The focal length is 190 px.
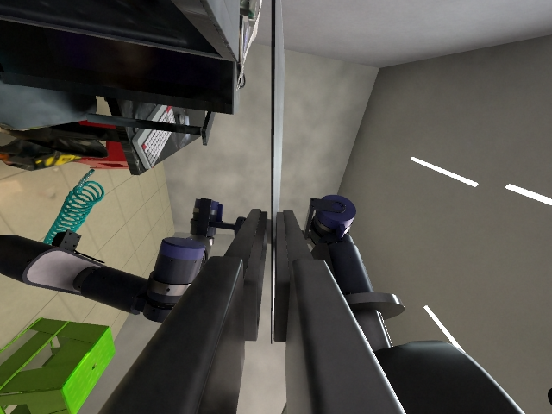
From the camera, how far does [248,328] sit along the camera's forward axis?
44 mm

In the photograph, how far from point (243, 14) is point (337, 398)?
0.625 metres

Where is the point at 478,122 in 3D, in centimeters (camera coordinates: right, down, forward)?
(141.9, -59.6, 131.5)

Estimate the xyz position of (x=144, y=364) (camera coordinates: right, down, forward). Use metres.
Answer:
(-0.013, 0.016, 0.019)

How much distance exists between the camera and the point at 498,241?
1170mm

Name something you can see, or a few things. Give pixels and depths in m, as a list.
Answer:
- green plastic stool (57, 392): 0.905 m
- teal coiled air hose (91, 203): 0.603 m
- thin dark rectangular panel (273, 81): 0.038 m

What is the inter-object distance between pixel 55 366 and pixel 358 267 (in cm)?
159.6

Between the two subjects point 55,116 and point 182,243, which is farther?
point 55,116

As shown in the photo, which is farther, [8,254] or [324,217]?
[324,217]

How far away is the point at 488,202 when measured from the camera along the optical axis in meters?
1.232

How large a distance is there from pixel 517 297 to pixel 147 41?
1.912 m

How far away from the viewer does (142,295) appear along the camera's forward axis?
10.42 inches

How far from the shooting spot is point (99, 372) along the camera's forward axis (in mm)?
1148

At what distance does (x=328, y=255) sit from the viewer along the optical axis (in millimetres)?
405

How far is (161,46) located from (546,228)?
1.775m

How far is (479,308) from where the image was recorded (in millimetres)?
1246

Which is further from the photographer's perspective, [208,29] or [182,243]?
[182,243]

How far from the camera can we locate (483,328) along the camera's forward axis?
1.218 meters
